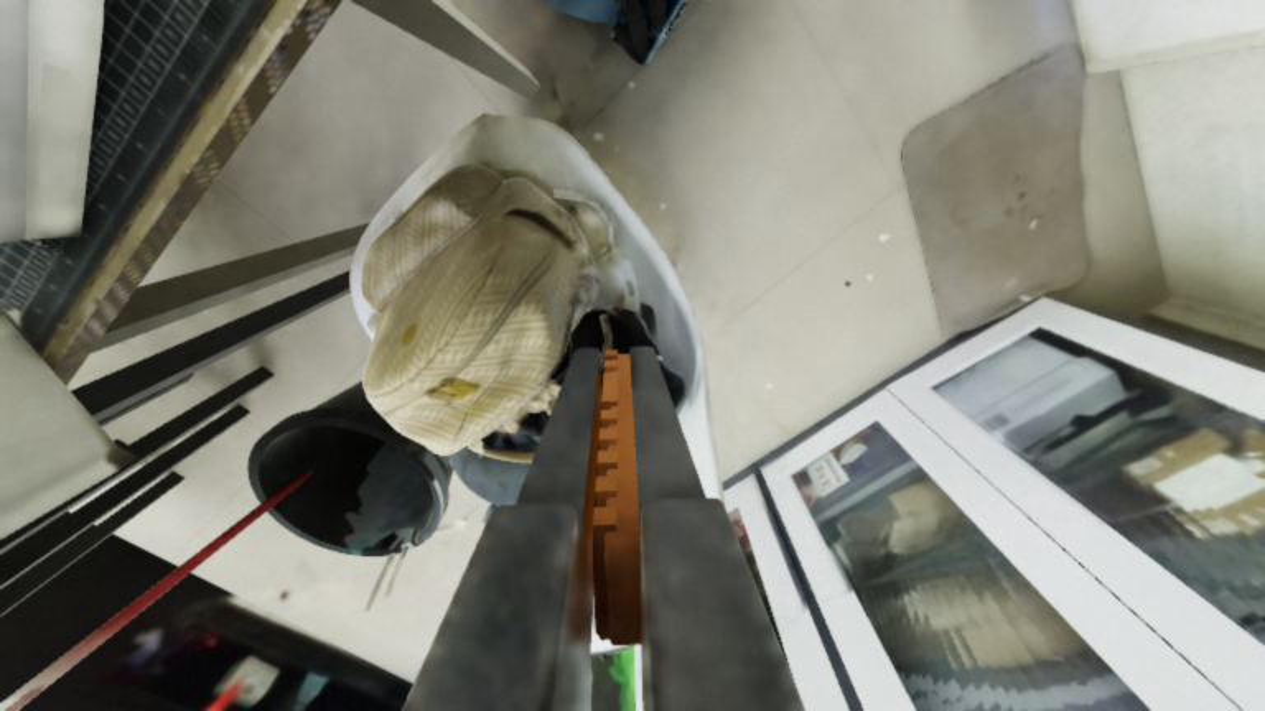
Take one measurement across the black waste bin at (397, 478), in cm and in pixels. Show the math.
True size ~ 40.2 cm
Edge pixels: (289, 415), (418, 544)
Size in the image = sqrt((418 - 289)**2 + (544 - 415)**2) = 182 px
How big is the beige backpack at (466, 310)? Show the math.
True size ~ 32.8 cm
Edge pixels: (416, 440), (519, 177)
Size in the image = sqrt((519 - 416)**2 + (440 - 177)**2) = 282 px
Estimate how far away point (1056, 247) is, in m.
1.064
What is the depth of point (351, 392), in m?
0.952
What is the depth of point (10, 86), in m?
0.199
